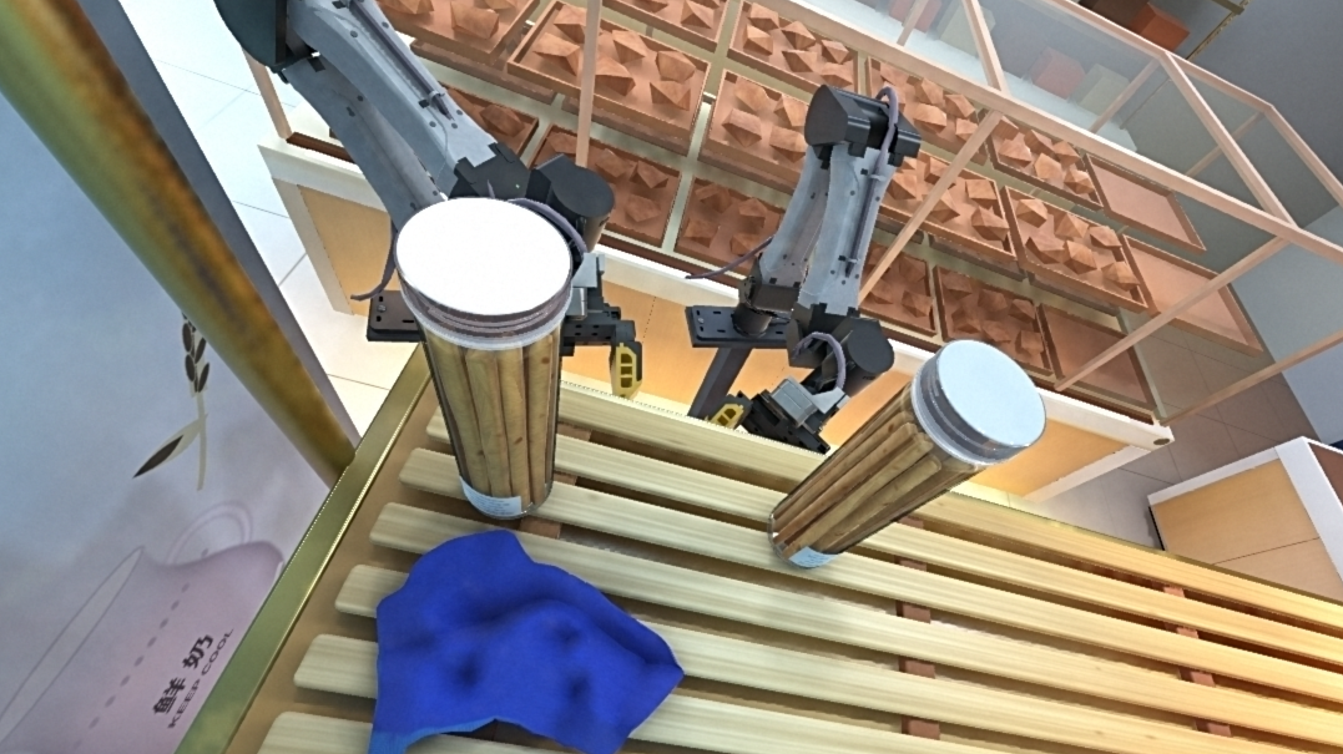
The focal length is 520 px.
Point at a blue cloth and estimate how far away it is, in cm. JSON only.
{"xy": [494, 653], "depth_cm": 26.6}
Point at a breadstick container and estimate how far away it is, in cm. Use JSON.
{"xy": [844, 491], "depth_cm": 28.6}
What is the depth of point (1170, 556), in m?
0.529
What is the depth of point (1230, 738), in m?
0.422
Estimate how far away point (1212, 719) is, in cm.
43.1
